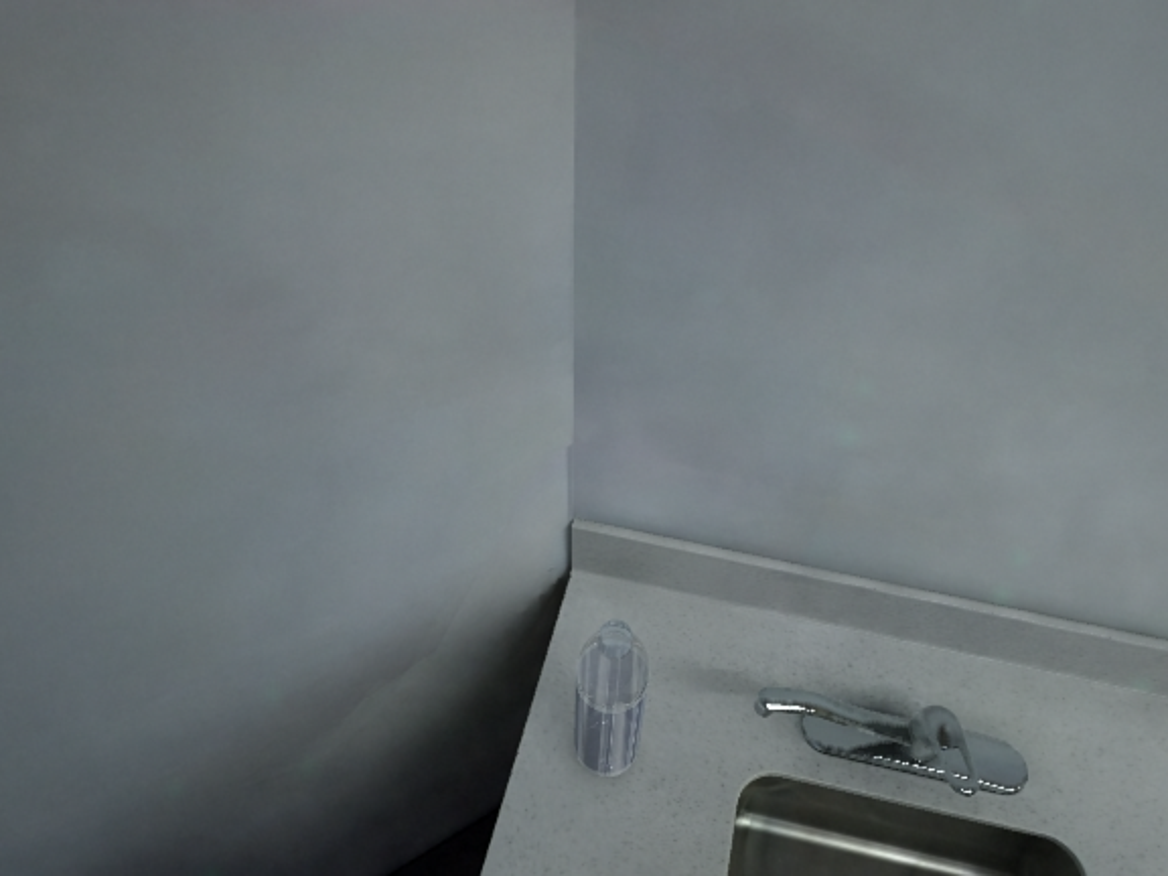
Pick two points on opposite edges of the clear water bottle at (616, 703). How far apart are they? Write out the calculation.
Real size ≈ 6.7 cm
Endpoints: (576, 702), (644, 704)
Size in the image = √((644 - 576)² + (704 - 702)²) = 68 px
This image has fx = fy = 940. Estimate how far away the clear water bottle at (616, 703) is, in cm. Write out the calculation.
Distance from the camera = focal length × real size / size in the image = 940 × 6.7 / 68 = 92.6 cm
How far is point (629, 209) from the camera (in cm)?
77.3
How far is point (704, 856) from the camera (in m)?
1.00
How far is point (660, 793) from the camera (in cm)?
104.4
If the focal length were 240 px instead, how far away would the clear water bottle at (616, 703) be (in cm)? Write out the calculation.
Distance from the camera = focal length × real size / size in the image = 240 × 6.7 / 68 = 23.6 cm
